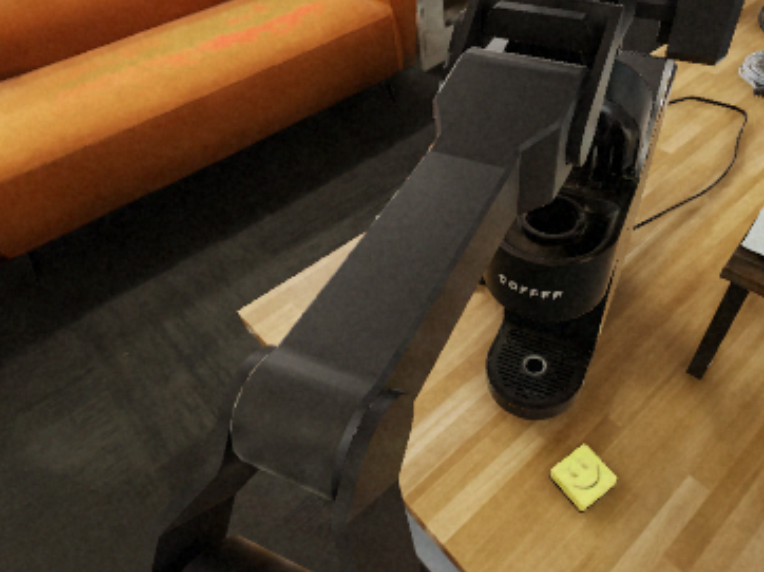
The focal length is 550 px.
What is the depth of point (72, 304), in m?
1.771
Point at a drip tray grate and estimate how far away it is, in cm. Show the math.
Location: (501, 351)
Opposite edges: (489, 355), (577, 384)
Span in pixels = √((577 − 489)² + (384 − 355)²) = 93 px
Physical span ≈ 11.1 cm
Distance from the camera = focal length × physical span / span in pixels = 550 × 11.1 / 93 = 65.6 cm
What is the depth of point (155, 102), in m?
1.740
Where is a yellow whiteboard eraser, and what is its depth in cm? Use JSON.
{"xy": [585, 486], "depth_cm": 58.2}
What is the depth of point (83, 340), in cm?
167.8
